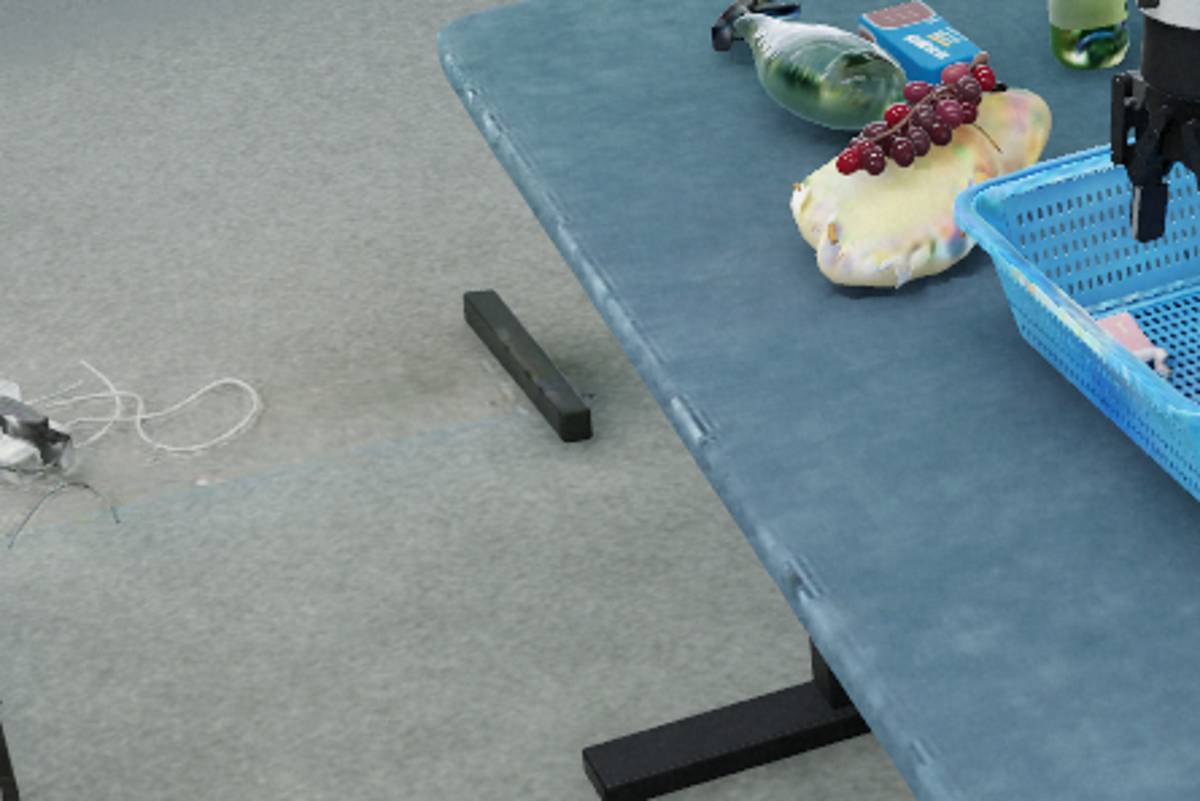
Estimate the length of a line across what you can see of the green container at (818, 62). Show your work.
True span ≈ 7.5 cm
Edges: (800, 118), (831, 27)
Span in pixels = √((831 − 800)² + (118 − 27)²) = 96 px
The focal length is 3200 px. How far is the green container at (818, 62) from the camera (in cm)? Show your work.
Depth = focal length × true span ÷ span in pixels = 3200 × 7.5 ÷ 96 = 250.0 cm
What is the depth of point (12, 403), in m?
3.61
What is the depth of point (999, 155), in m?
2.28
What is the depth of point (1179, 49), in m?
1.90
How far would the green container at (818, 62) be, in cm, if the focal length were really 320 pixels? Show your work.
Depth = focal length × true span ÷ span in pixels = 320 × 7.5 ÷ 96 = 25.0 cm
